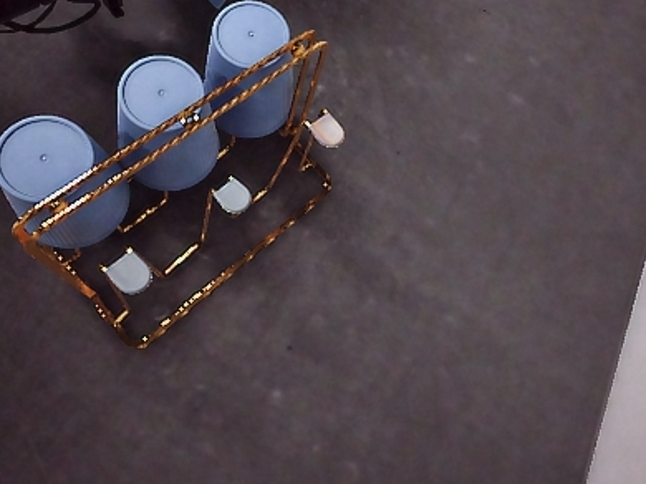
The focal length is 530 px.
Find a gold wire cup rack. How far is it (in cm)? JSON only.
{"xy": [121, 275], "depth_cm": 31.0}
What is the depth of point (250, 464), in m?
0.42
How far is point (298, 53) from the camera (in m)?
0.36
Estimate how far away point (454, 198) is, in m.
0.55
